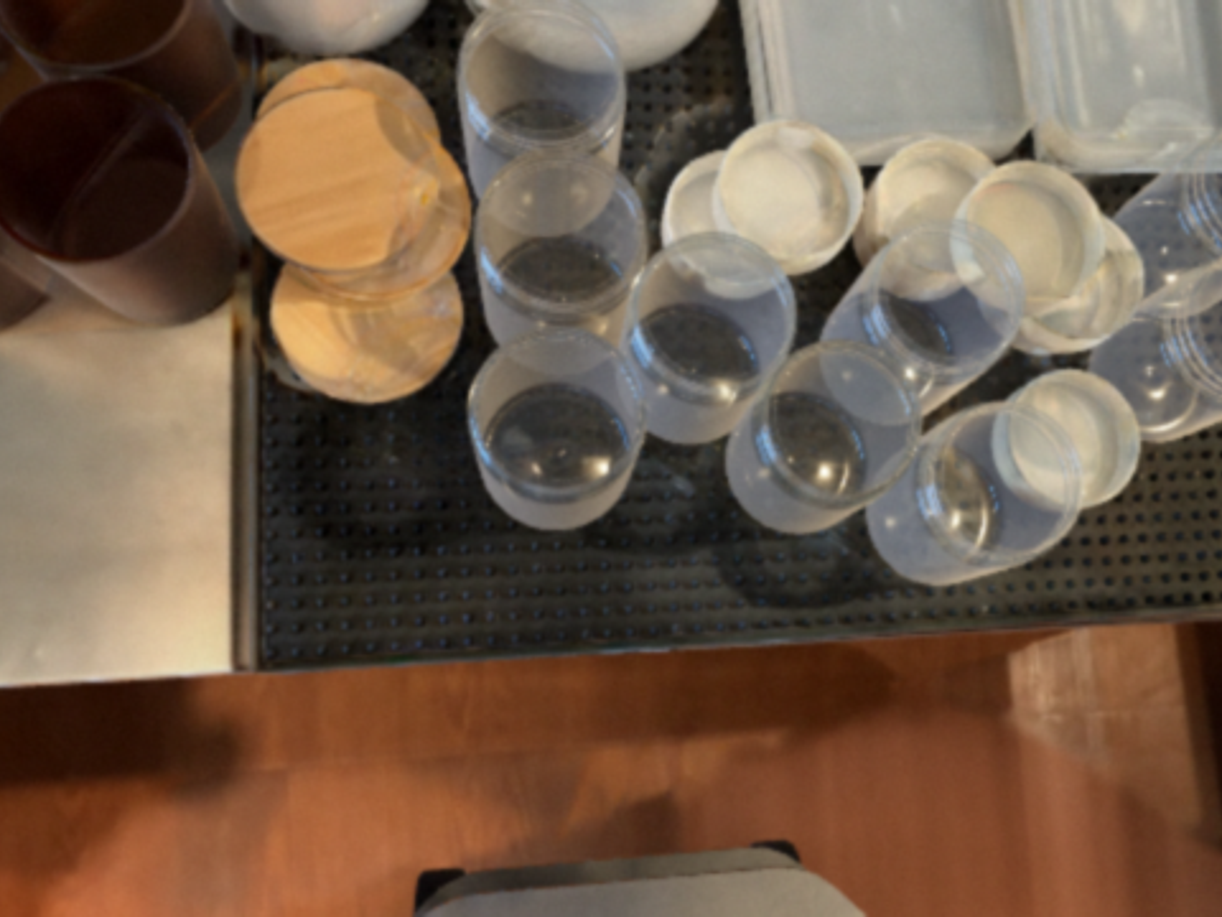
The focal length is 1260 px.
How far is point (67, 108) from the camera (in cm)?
44.9
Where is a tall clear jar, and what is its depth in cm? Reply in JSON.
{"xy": [996, 469], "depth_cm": 54.4}
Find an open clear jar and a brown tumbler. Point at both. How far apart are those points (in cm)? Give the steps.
Open clear jar: at (1190, 355), depth ≈ 49.3 cm
Brown tumbler: at (136, 205), depth ≈ 51.5 cm
Difference across the image ≈ 42.8 cm
Depth difference = 51.5 - 49.3 = 2.2 cm
Straight-line distance = √(difference across the image² + depth difference²) = √(42.8² + 2.2²) = 42.9 cm
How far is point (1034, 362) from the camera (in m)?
0.58
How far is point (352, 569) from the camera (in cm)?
50.5
